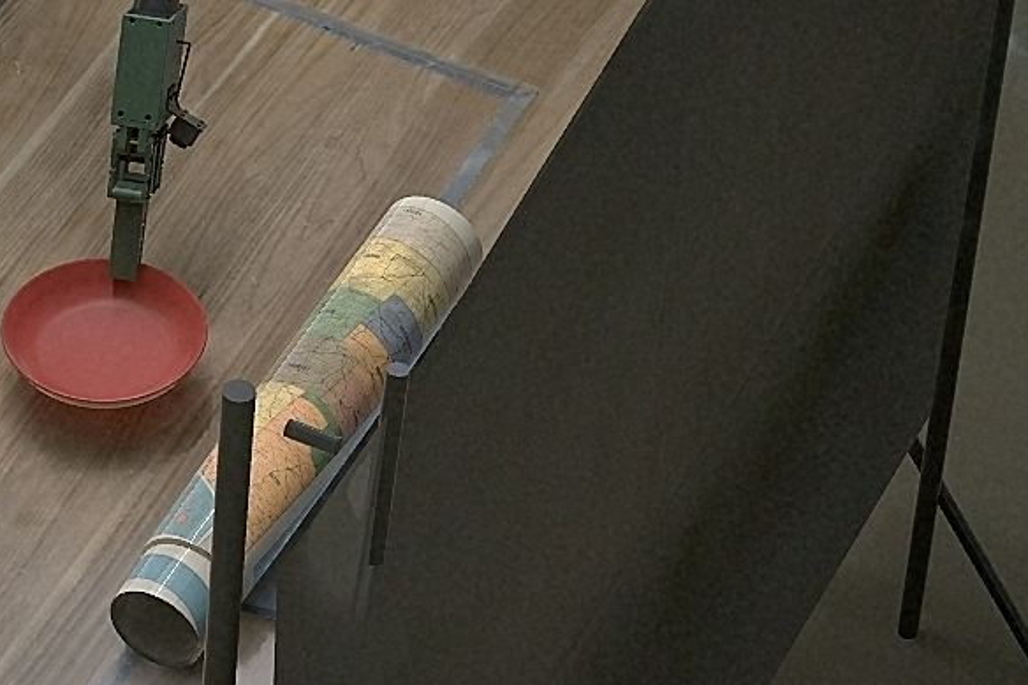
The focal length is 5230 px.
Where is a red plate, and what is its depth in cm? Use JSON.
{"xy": [83, 321], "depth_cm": 438.7}
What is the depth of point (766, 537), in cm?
461.0
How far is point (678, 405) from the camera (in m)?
4.14
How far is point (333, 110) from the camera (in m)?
4.62
